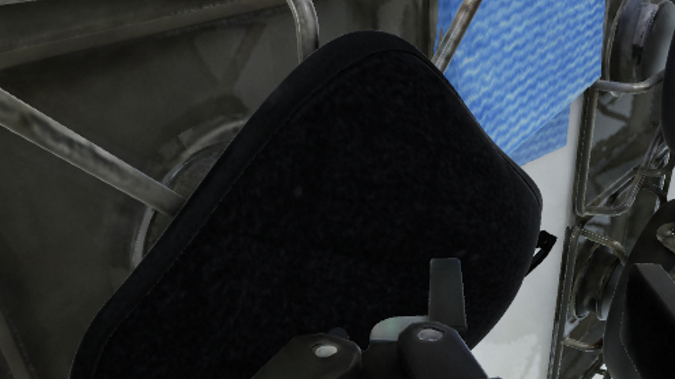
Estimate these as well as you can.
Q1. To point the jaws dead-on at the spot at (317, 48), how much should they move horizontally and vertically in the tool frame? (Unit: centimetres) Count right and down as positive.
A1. (-6.1, -5.5)

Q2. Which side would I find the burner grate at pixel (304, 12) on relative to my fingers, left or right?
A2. left

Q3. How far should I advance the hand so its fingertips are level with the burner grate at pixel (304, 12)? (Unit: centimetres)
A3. 5.5

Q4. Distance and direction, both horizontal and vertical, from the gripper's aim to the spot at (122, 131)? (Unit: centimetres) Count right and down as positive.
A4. (-12.8, -2.8)

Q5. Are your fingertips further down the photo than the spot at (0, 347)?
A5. no

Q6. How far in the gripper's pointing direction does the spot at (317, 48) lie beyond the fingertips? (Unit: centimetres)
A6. 5.7

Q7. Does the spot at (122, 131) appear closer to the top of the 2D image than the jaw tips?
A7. yes

